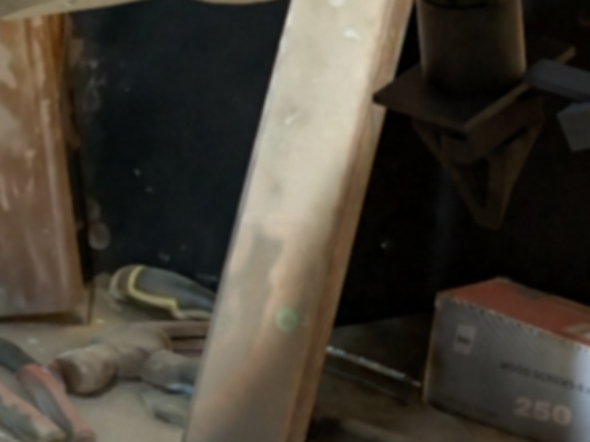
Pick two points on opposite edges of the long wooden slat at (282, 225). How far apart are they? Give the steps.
True span ≈ 7.0 cm
Opposite edges: (237, 214), (353, 242)
Apparent span = √((353 - 237)² + (242 - 214)²) = 119 px
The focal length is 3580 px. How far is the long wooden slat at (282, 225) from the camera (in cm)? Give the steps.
Depth = focal length · true span / apparent span = 3580 · 7.0 / 119 = 210.6 cm
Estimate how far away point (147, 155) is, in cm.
227.2
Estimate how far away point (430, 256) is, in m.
2.25
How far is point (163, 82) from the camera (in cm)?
225.7
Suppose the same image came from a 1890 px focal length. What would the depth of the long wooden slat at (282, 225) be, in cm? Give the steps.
Depth = focal length · true span / apparent span = 1890 · 7.0 / 119 = 111.2 cm
